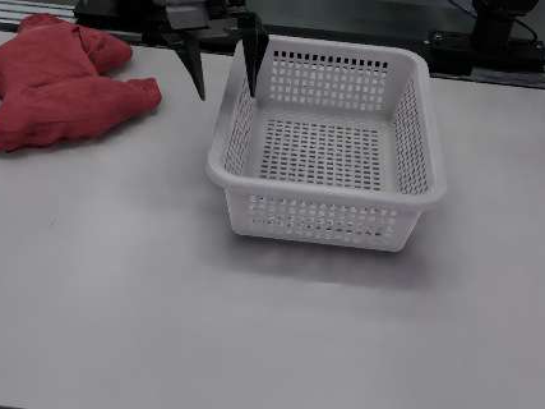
Prompt: Along the viewing direction, how far away is point x=527, y=77 in millimeters? Use a full sentence.
Response: The camera is separated from point x=527, y=77 by 1243 mm.

Prompt: Please report how much more distance separates the camera from point x=373, y=53 than from the white plastic basket at pixel x=420, y=155. Answer in millimeters. Use a full sentence.
Response: The distance from the camera to point x=373, y=53 exceeds that to the white plastic basket at pixel x=420, y=155 by 155 mm.

Prompt: Looking at this photo, what's the depth of point x=406, y=139 in millimeters? Use a full sentence.
Response: The camera sees point x=406, y=139 at a depth of 968 mm.

Prompt: How far would I have to move to get from the white plastic basket at pixel x=420, y=155 to point x=527, y=77 in a straight line in millimeters? Use a full sentence.
Response: Point x=527, y=77 lies at a distance from the white plastic basket at pixel x=420, y=155 of about 467 mm.

Prompt: How far is point x=406, y=139 located from point x=329, y=274 in millimeters? Use a full sentence.
Response: Between point x=406, y=139 and point x=329, y=274, the distance is 237 mm.

Prompt: Can you tell how far point x=189, y=182 is from the camera in millimeters? Use a full sentence.
Response: The distance from the camera to point x=189, y=182 is 951 mm.

Prompt: Can you see whether point x=329, y=274 or point x=107, y=93 is farther from the camera? Use a full sentence.
Response: Of point x=329, y=274 and point x=107, y=93, the more distant from the viewpoint is point x=107, y=93.

Prompt: What's the z-distance of point x=342, y=15 from the camera in millimeters? Use a full sentence.
Response: The depth of point x=342, y=15 is 1443 mm.

